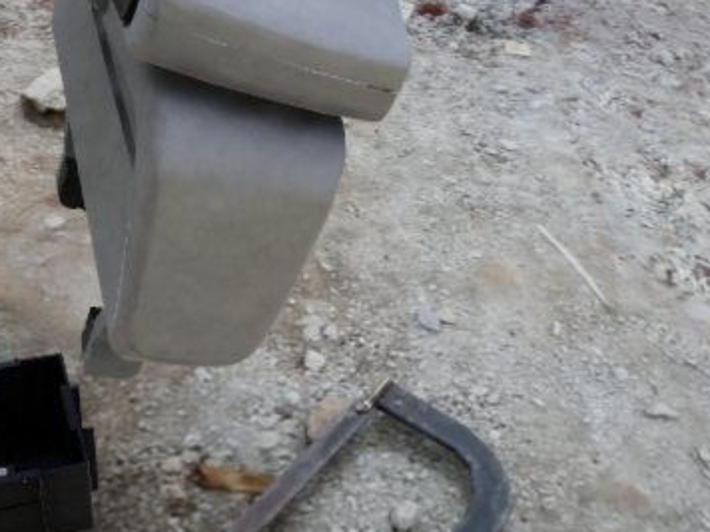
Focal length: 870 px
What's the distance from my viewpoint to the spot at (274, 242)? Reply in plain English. The spot at (274, 242) lies at roughly 214 millimetres from the camera.
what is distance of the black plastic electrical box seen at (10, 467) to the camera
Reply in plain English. The camera depth at the black plastic electrical box seen at (10, 467) is 341 millimetres.
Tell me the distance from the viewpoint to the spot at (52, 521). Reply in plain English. The range from the camera to the spot at (52, 521) is 360 millimetres.
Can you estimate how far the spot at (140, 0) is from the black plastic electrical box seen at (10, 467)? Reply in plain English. The Euclidean distance from the black plastic electrical box seen at (10, 467) to the spot at (140, 0) measures 223 millimetres.
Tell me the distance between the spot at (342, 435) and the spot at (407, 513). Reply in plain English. Going straight from the spot at (342, 435) to the spot at (407, 513) covers 49 millimetres.
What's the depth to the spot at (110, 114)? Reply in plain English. In camera coordinates, the spot at (110, 114) has a depth of 254 millimetres.
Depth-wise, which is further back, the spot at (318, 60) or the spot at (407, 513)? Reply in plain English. In this photo, of the spot at (318, 60) and the spot at (407, 513), the more distant one is the spot at (407, 513).
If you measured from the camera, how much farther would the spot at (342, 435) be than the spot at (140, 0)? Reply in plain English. The front-to-back separation from the spot at (140, 0) back to the spot at (342, 435) is 228 millimetres.
